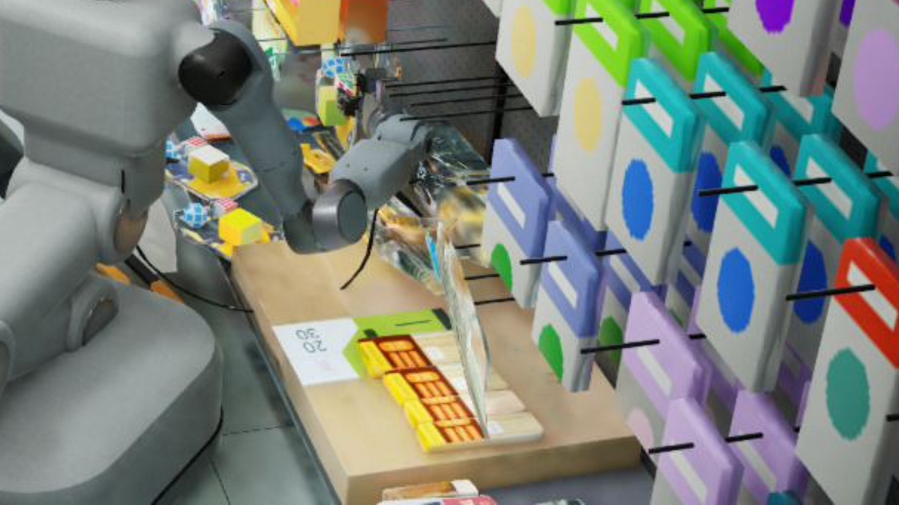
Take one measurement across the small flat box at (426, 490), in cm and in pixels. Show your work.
Actual span ≈ 14.4 cm
Edges: (383, 493), (475, 487)
Span in the image = √((475 − 383)² + (493 − 487)²) = 92 px
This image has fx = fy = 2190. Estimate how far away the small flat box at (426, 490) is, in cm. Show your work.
Distance = focal length × actual span / span in the image = 2190 × 14.4 / 92 = 342.8 cm
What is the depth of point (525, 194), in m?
2.996
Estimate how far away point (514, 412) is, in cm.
349.6
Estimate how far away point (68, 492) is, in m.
3.249
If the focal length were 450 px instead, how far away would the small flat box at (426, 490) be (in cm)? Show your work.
Distance = focal length × actual span / span in the image = 450 × 14.4 / 92 = 70.4 cm
